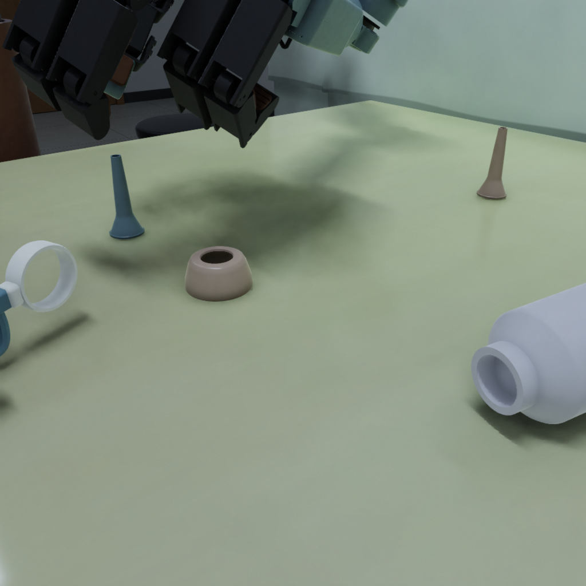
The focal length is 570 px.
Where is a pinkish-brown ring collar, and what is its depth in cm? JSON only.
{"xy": [221, 267], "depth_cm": 29.8}
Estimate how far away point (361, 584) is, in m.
0.161
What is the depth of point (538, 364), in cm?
19.8
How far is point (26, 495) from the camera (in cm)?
18.8
